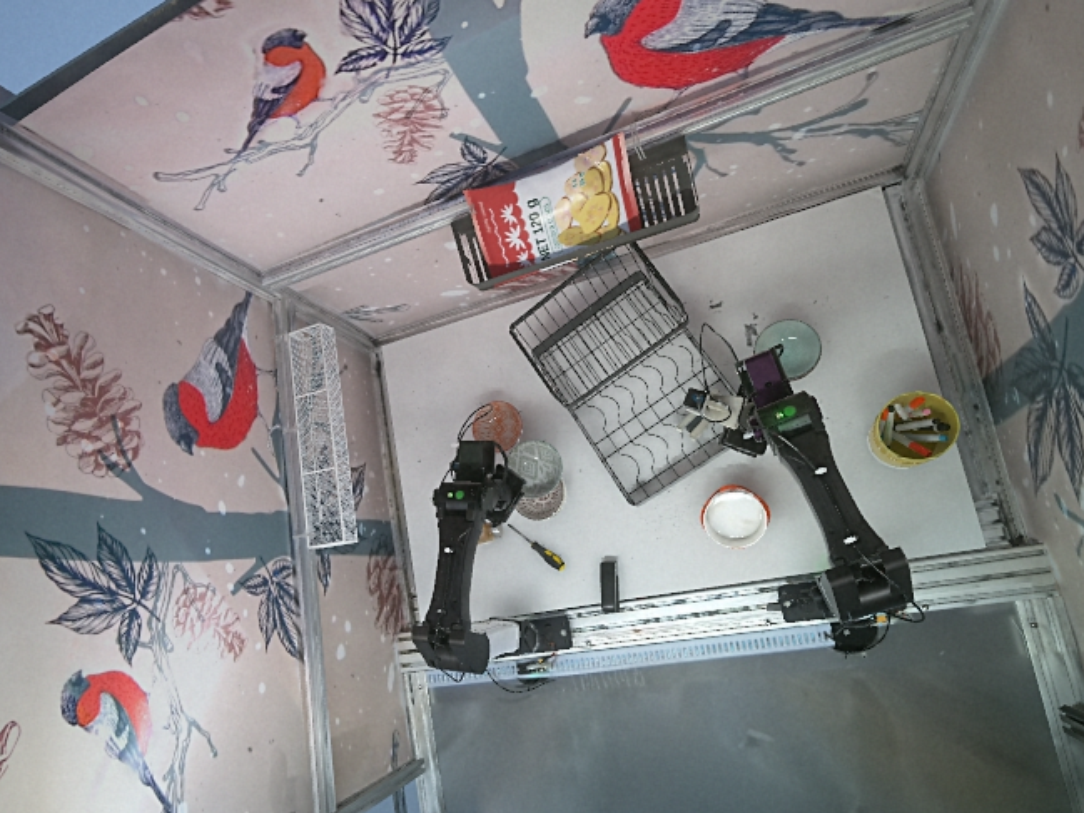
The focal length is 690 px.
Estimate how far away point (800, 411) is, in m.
0.93
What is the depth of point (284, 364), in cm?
138.5
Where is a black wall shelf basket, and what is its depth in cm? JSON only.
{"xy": [647, 159], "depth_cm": 110.1}
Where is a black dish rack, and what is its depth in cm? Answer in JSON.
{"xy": [618, 292], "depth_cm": 145.4}
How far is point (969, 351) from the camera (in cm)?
127.4
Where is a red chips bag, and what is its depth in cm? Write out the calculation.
Position in the image: (575, 211)
Edges: (476, 232), (630, 180)
Size in pixels = √((630 - 476)² + (232 - 180)²) = 163 px
Actual size ≈ 26.6 cm
Distance = focal length · actual size / size in pixels = 690 · 26.6 / 163 = 112.6 cm
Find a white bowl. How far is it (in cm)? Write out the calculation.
Position in the image: (729, 530)
Edges: (722, 545), (749, 492)
Size in pixels = √((749 - 722)² + (545 - 492)²) = 59 px
Actual size ≈ 11.2 cm
Distance = focal length · actual size / size in pixels = 690 · 11.2 / 59 = 131.0 cm
